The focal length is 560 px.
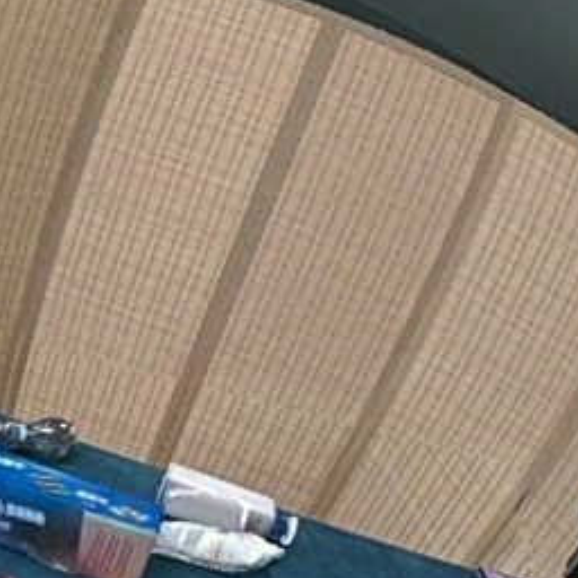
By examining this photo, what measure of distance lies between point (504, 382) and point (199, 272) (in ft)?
2.788

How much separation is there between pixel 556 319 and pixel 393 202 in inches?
20.63

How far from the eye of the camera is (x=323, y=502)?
150.7 cm

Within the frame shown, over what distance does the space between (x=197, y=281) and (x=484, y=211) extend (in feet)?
2.481

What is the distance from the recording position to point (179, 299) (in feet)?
4.686

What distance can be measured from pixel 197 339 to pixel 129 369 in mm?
204

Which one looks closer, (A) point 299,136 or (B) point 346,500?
(A) point 299,136

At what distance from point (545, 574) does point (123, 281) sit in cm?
137.9

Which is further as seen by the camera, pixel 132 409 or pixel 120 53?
pixel 132 409

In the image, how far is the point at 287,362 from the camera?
4.769 feet

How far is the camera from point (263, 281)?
1.426 metres

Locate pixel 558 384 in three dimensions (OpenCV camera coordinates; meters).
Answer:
(0.748, 0.214, 1.422)

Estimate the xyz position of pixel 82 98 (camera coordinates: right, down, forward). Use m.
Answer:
(-0.485, -0.505, 1.311)

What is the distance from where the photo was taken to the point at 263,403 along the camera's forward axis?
1469mm

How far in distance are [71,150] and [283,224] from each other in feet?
1.853

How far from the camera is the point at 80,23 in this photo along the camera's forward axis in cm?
122.2

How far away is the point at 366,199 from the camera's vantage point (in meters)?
1.397

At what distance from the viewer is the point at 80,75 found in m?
1.280

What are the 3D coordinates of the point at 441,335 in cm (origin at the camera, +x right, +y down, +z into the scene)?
(39.7, 10.5, 143.5)

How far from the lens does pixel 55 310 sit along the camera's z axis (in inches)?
55.80

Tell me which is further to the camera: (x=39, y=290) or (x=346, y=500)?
(x=346, y=500)
